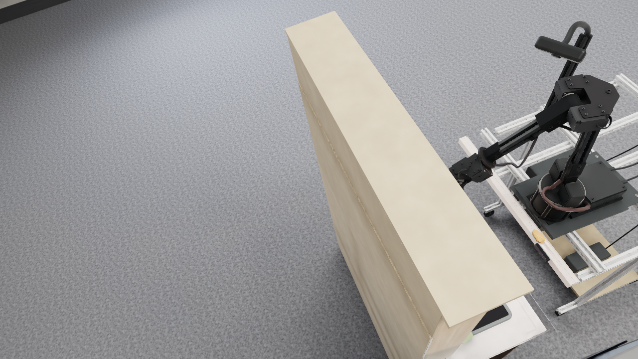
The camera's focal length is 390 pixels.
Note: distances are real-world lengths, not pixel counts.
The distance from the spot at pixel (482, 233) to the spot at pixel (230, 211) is 4.9 feet.
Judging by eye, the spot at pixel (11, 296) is 5.9 feet from the camera.
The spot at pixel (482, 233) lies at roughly 1.7 feet from the camera.
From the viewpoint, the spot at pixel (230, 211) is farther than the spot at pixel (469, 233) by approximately 4.4 feet.
